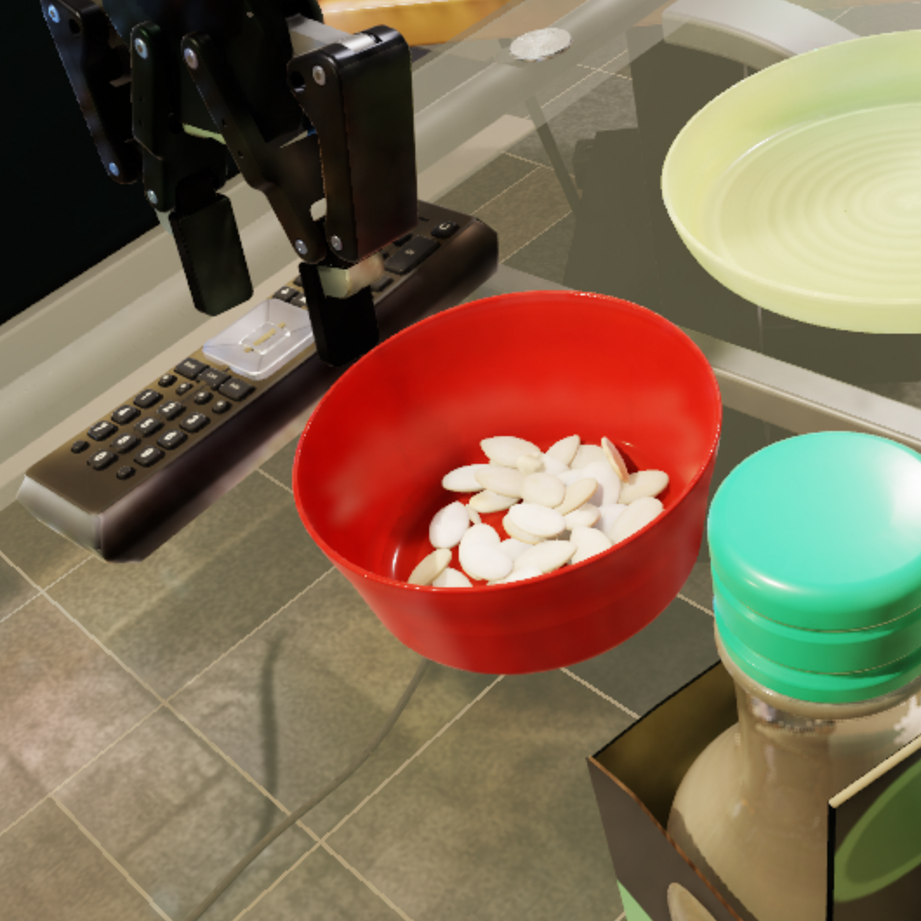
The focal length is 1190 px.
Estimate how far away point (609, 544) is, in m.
0.344
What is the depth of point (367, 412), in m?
0.359
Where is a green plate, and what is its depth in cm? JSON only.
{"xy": [819, 233], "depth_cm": 44.5}
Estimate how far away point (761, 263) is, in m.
0.438
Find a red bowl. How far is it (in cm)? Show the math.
Location: (522, 364)
Edges: (368, 605), (689, 337)
Size in the image = sqrt((689 - 368)**2 + (605 - 337)**2) = 418 px
Actual size ~ 11.9 cm
Depth = focal length * actual size / size in the image = 1190 * 11.9 / 418 = 33.9 cm
